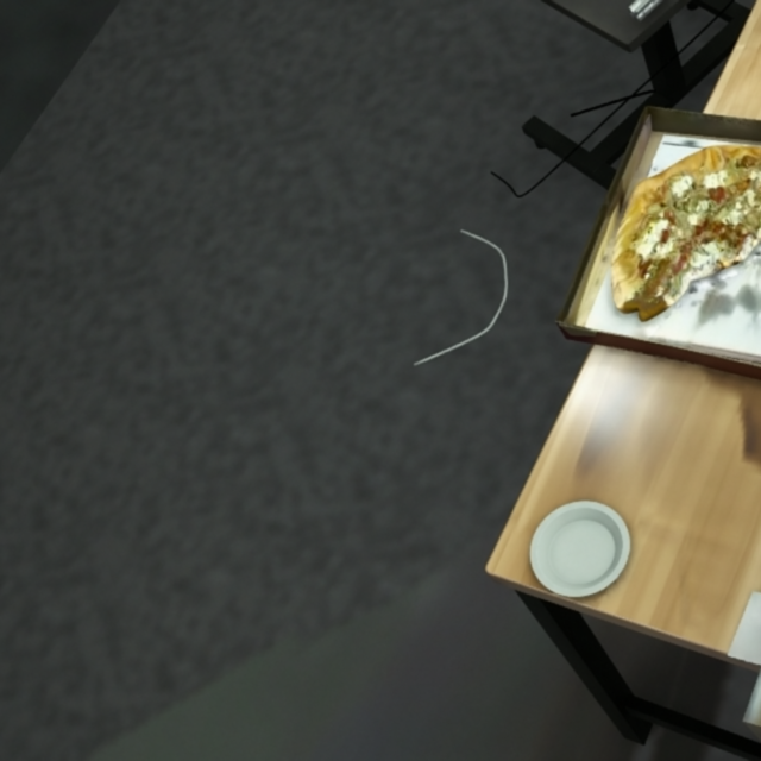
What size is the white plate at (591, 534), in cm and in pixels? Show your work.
Actual size ≈ 15.2 cm
Opposite edges: (530, 548), (629, 548)
Size in pixels = 629 - 530 = 99 px
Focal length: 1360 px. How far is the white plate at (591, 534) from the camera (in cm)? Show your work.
Depth = focal length · actual size / size in pixels = 1360 · 15.2 / 99 = 208.8 cm
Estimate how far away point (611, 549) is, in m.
2.02
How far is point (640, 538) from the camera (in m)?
2.02
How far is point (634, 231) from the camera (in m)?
2.28
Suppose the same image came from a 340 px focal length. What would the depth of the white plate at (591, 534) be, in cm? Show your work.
Depth = focal length · actual size / size in pixels = 340 · 15.2 / 99 = 52.2 cm
